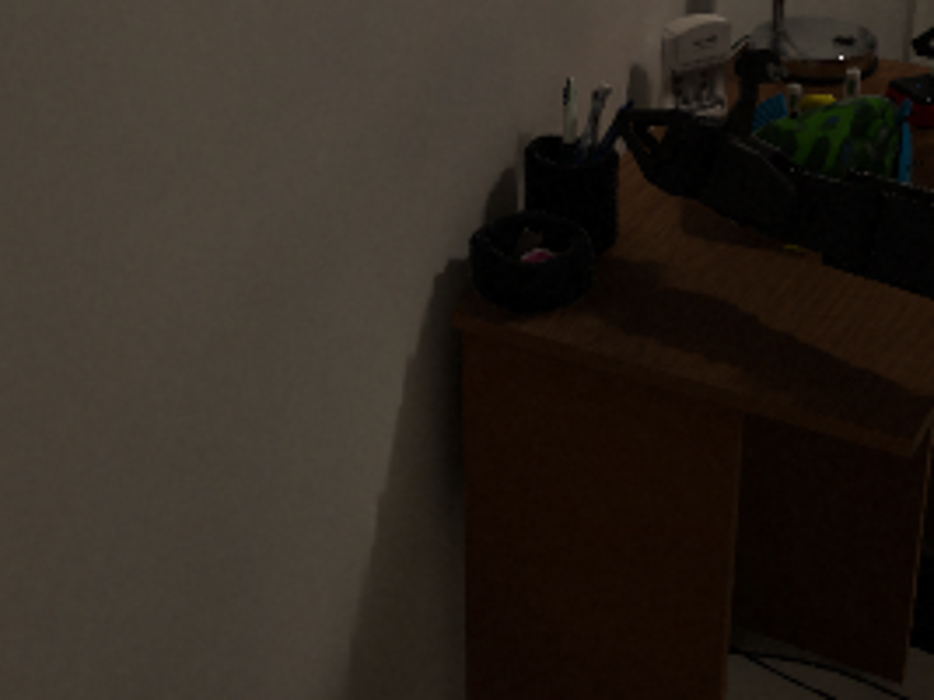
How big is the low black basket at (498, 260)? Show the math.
Physical size ≈ 10.5 cm
Opposite edges: (468, 262), (593, 262)
Apparent size = 593 - 468 = 125 px
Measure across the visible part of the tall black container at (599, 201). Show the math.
Physical size ≈ 8.3 cm
Opposite edges: (524, 194), (619, 194)
Apparent size = 619 - 524 = 95 px
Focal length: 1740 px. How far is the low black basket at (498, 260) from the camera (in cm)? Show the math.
Distance from the camera = focal length * physical size / apparent size = 1740 * 10.5 / 125 = 146.2 cm
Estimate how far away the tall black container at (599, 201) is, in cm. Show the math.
Distance from the camera = focal length * physical size / apparent size = 1740 * 8.3 / 95 = 152.0 cm
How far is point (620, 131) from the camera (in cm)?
151.3
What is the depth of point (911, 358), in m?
1.374
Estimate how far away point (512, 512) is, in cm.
154.7
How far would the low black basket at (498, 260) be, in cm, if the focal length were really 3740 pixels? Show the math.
Distance from the camera = focal length * physical size / apparent size = 3740 * 10.5 / 125 = 314.2 cm
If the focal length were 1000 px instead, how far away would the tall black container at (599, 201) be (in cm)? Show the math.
Distance from the camera = focal length * physical size / apparent size = 1000 * 8.3 / 95 = 87.4 cm
